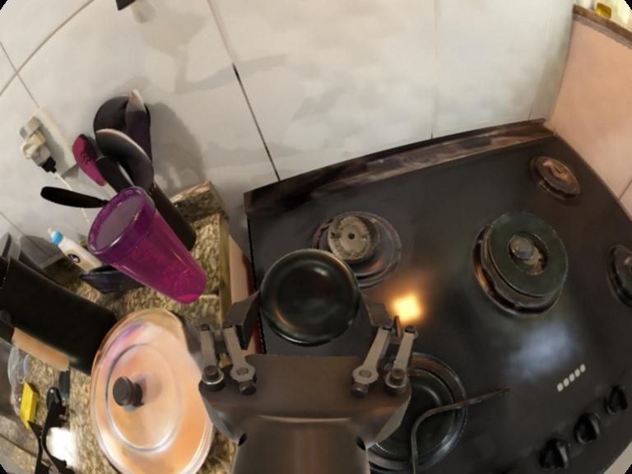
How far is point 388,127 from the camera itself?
44.9 cm

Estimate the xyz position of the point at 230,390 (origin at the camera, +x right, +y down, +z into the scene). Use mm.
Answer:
(-36, 65, 96)

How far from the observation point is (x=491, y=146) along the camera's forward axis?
466 millimetres

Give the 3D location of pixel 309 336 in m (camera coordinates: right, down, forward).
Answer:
(-0.005, 0.073, 0.187)

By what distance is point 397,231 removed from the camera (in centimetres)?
40.7

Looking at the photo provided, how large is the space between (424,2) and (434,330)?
47.3 centimetres

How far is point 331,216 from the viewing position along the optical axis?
45.1cm

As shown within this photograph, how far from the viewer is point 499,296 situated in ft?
1.00

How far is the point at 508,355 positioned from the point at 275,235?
403 millimetres

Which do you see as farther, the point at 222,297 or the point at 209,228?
the point at 209,228

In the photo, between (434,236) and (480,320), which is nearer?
(480,320)

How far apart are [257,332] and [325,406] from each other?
478 millimetres

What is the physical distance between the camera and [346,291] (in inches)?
7.87

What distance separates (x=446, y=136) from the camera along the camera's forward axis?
0.48m

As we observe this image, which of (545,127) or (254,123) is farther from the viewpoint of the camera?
(545,127)

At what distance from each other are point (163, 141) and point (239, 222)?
9.50 inches

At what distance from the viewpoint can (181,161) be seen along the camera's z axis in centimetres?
40.7

